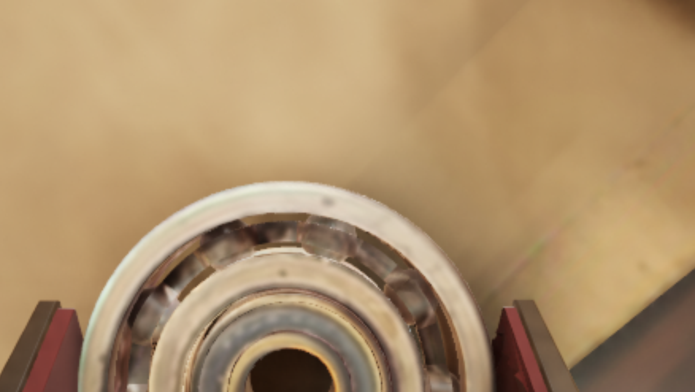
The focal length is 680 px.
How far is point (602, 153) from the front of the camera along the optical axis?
0.156m

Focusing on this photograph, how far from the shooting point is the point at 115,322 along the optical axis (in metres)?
0.115

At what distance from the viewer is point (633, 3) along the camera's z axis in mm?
157

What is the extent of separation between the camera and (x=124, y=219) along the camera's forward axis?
5.86 inches

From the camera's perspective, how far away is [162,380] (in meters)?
0.116

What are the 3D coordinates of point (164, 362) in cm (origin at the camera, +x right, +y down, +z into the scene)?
(-3.2, 2.9, 11.6)

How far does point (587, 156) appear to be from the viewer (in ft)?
0.510

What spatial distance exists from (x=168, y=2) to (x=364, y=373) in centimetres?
9.1

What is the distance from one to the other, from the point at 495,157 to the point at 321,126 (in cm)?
3.9

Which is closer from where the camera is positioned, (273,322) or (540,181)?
(273,322)

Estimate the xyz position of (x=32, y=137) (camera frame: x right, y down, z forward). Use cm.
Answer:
(-7.0, -1.3, 14.7)

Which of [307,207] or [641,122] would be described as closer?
[307,207]

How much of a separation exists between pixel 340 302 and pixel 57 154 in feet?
0.247

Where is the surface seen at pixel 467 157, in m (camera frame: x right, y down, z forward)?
(0.026, -0.008, 0.154)

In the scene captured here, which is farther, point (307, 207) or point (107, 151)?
point (107, 151)

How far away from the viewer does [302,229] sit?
4.87 inches

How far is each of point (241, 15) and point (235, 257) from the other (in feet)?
0.195

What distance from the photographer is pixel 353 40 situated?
0.500 feet

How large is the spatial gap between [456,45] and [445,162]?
2.6 centimetres

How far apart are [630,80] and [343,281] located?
3.31 inches

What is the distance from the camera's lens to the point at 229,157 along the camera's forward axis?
15.0 cm
